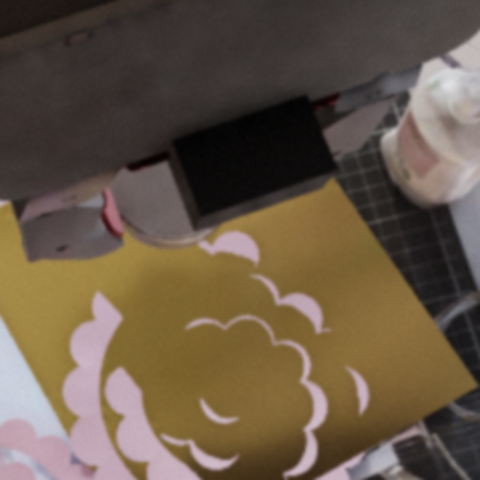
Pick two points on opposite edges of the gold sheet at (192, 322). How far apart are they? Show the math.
Actual size: about 20.3 cm
Edge pixels: (50, 404), (365, 223)
Size in pixels = sqrt((365 - 50)^2 + (404 - 223)^2) = 363 px
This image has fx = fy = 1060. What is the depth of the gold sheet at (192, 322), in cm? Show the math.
Distance = focal length * actual size / size in pixels = 1060 * 20.3 / 363 = 59.3 cm
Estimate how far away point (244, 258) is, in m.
0.59
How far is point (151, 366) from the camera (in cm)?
58.0
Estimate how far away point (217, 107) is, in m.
0.28
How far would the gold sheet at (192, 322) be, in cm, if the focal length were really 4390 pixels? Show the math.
Distance = focal length * actual size / size in pixels = 4390 * 20.3 / 363 = 245.5 cm
